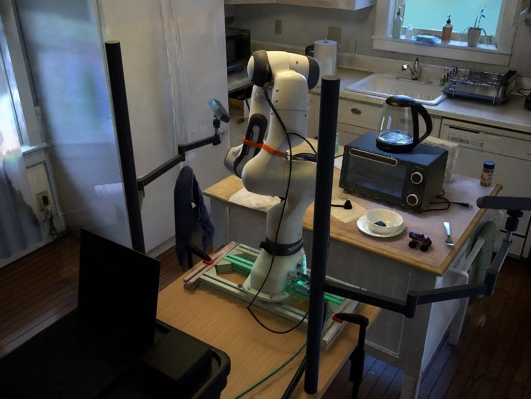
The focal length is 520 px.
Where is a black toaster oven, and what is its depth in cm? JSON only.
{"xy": [394, 173], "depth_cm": 202.0}
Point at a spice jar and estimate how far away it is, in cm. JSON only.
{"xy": [488, 169], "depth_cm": 220.0}
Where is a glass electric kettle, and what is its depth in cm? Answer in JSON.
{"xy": [393, 139], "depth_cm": 200.8}
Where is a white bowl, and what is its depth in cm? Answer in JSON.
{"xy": [394, 217], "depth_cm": 194.8}
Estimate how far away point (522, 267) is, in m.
3.26
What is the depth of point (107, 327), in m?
1.17
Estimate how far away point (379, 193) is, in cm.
208.0
